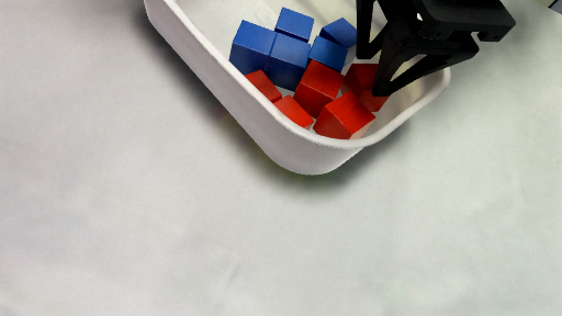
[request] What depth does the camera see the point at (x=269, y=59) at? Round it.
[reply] It's 31 cm away.
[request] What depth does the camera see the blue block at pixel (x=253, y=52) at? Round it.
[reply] It's 30 cm away.
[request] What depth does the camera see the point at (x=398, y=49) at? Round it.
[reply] It's 24 cm away.
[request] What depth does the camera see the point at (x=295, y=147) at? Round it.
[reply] It's 25 cm away.
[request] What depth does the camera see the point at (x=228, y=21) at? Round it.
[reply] It's 36 cm away.
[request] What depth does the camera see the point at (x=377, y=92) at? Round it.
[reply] It's 30 cm away.
